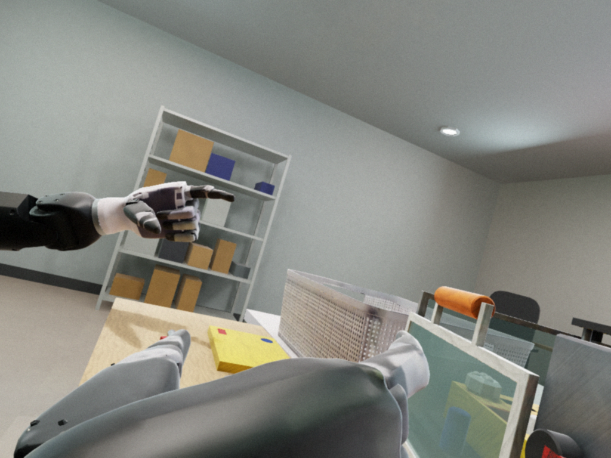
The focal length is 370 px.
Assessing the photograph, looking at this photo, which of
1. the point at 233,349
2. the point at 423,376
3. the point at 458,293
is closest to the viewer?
the point at 423,376

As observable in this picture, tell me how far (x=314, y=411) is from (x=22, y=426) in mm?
1831

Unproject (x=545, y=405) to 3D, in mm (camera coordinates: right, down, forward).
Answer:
(123, 91, 190)

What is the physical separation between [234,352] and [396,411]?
42.0 cm

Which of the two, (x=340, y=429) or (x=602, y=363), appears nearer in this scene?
(x=340, y=429)

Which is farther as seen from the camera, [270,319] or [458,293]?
[270,319]

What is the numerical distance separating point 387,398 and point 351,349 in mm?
368

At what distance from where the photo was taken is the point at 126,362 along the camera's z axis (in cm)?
13.5

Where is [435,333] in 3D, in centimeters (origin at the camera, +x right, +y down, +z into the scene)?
(11.2, 9.1, 32.1)

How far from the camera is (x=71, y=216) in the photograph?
1.698 ft

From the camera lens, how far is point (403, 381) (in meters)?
0.116

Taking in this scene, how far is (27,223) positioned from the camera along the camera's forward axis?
1.641 feet

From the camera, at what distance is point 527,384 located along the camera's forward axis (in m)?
0.198

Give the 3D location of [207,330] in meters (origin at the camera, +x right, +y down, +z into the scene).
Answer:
(-0.159, 0.164, 0.599)

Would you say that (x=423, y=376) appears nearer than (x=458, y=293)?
Yes

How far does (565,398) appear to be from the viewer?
180 millimetres

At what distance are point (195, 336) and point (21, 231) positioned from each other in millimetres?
274

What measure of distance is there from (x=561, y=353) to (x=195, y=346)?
43.5 cm

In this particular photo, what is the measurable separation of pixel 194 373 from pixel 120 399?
0.338 metres

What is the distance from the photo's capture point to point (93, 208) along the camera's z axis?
53.0 cm

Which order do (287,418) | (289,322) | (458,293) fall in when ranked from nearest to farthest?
(287,418) < (458,293) < (289,322)

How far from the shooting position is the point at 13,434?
1.342m

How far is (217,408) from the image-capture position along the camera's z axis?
8.0cm
